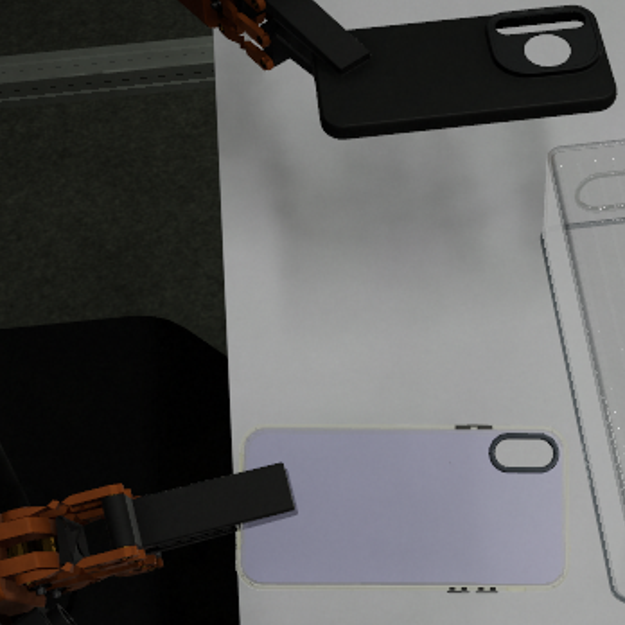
Give me the longest visible dimension of the black phone case at (485, 88). Reply in plain English.
It's 165 mm long.
